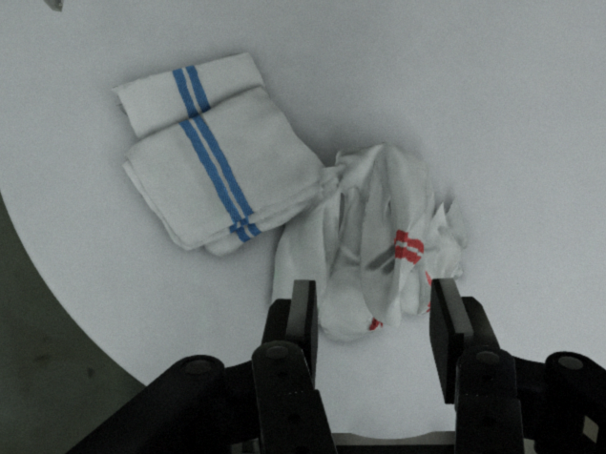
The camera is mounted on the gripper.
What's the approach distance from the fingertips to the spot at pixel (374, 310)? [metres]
Roughly 0.360 meters
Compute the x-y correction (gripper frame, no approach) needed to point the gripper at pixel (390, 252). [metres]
Right: 0.029 meters, then down: 0.160 meters
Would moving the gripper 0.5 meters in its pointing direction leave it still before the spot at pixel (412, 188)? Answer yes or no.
No
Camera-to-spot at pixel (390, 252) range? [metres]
Roughly 0.631 meters
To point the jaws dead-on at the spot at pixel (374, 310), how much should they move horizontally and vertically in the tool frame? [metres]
Right: 0.011 meters, then down: 0.200 meters
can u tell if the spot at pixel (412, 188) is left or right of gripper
Right
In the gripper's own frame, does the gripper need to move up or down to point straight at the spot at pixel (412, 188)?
Down
